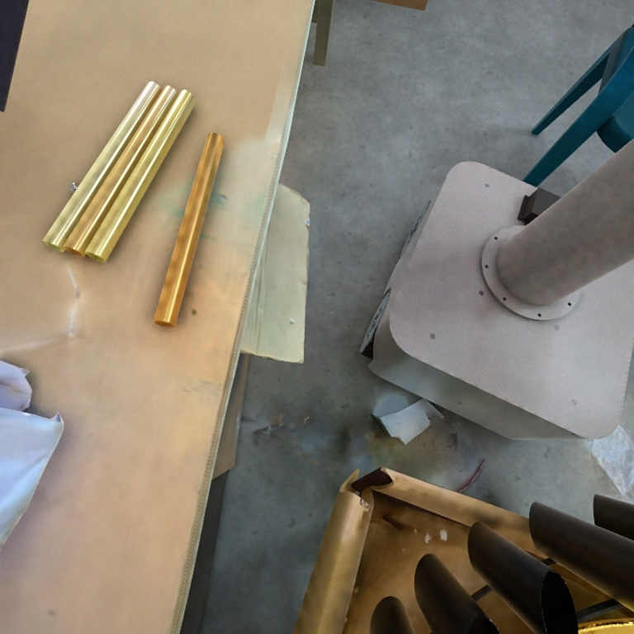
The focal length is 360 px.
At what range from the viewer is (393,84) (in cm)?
146.6

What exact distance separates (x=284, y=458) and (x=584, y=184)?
0.894 m

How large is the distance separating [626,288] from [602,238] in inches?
15.59

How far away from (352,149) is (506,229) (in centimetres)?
68.1

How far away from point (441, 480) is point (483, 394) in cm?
35.0

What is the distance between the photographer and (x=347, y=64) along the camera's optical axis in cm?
147.5

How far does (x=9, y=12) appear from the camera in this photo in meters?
0.155

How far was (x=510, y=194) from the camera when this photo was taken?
0.952m

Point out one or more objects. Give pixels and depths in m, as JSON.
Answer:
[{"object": "copper-orange tube", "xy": [194, 204], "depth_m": 0.250}, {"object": "teal chair", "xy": [617, 130], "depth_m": 0.876}, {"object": "gold tube", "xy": [62, 232], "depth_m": 0.235}]

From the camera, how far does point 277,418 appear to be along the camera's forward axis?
1.007 m

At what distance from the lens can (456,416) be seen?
3.479 feet

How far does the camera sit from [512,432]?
0.941m

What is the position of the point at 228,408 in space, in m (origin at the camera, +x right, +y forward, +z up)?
(-0.179, 0.732, -0.184)

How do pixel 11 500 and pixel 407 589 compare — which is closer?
pixel 11 500

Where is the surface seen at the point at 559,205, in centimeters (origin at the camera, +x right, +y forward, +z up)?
(45.9, 68.7, 21.0)

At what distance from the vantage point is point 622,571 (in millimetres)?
183

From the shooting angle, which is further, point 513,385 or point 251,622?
point 251,622

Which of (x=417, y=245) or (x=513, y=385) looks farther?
(x=417, y=245)
